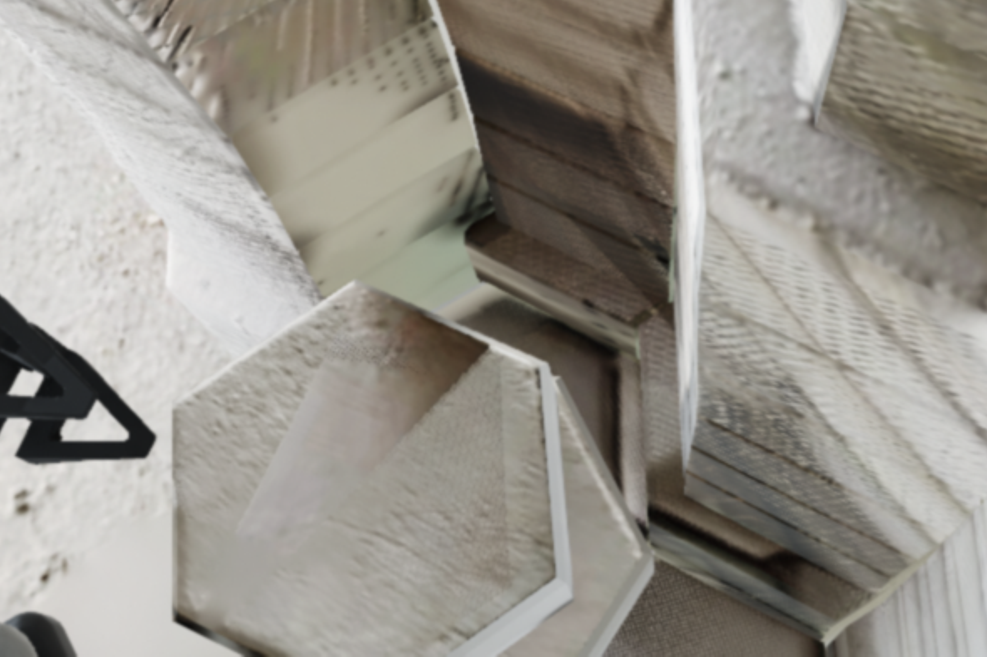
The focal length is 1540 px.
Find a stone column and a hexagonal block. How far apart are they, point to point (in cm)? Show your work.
Stone column: at (875, 285), depth ≈ 42.2 cm
Hexagonal block: at (422, 468), depth ≈ 77.9 cm
Difference across the image ≈ 18.8 cm
Depth difference = 77.9 - 42.2 = 35.7 cm
Straight-line distance = sqrt(difference across the image^2 + depth difference^2) = sqrt(18.8^2 + 35.7^2) = 40.3 cm
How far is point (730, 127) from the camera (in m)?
0.43
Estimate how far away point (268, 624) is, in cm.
75.8
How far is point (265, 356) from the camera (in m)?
0.80
